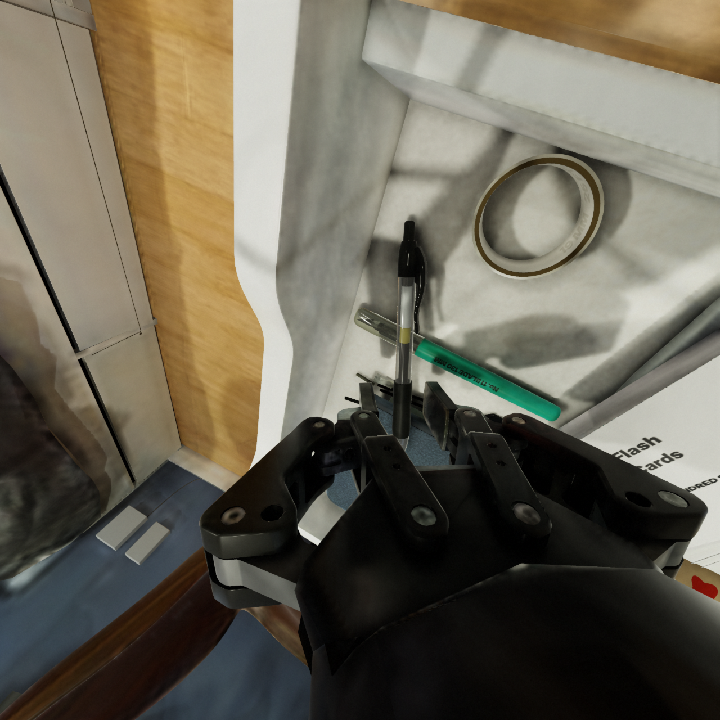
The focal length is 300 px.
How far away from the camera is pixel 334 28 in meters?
0.069

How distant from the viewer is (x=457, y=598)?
39 mm

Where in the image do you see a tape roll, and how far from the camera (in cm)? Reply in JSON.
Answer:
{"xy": [567, 255], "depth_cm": 11.8}

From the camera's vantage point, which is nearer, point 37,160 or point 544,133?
point 544,133

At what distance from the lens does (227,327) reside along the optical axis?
3.213ft

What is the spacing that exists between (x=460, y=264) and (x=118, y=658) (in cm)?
92.6

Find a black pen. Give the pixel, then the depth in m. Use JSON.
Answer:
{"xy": [401, 426], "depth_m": 0.182}

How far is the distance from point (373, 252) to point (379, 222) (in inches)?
0.64

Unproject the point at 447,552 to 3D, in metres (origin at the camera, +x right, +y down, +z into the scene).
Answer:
(0.020, 0.044, 0.067)

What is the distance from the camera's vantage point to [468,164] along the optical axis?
0.134 m

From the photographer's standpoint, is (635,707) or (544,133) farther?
(544,133)

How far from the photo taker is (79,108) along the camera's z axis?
2.229 feet

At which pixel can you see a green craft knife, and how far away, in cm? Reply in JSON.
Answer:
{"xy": [457, 364], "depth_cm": 17.4}

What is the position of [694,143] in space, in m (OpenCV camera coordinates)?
(0.078, -0.050, 0.068)

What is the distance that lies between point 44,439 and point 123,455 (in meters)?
0.443

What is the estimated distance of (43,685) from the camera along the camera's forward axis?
45.9 centimetres

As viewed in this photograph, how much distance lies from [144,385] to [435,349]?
1360 mm

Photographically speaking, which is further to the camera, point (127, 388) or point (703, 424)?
point (127, 388)

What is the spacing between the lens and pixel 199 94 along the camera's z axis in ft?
2.086

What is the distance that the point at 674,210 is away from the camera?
0.116 metres
